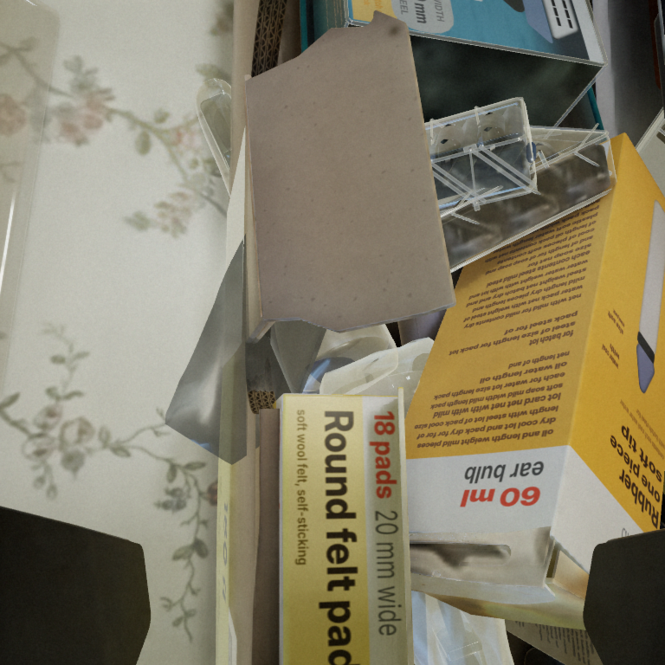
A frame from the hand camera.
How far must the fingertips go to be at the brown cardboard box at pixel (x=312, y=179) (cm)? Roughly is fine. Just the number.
8
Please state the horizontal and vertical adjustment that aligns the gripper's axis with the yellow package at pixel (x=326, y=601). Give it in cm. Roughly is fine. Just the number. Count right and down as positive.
(-1, 3)
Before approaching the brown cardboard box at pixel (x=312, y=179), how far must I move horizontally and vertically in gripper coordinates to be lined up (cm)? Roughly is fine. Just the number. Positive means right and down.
(-1, -4)
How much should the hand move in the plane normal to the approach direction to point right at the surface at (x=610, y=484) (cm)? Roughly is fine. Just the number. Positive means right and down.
(5, 2)
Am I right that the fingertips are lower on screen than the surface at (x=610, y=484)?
yes
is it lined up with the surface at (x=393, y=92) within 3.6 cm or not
no
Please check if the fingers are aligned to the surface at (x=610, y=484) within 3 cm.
no
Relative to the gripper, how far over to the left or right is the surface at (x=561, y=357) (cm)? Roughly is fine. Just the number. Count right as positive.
5
